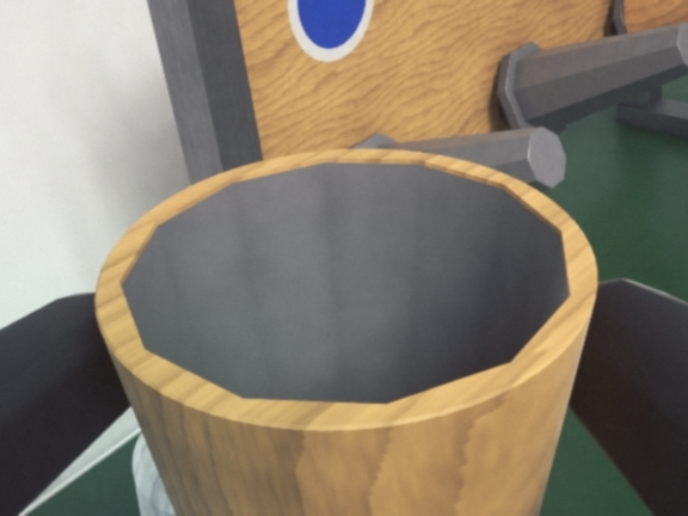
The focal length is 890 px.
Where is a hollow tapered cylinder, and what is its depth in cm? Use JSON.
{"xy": [228, 292], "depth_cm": 11.3}
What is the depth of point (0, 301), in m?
0.425
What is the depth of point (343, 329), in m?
0.125
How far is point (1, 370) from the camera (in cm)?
8.7
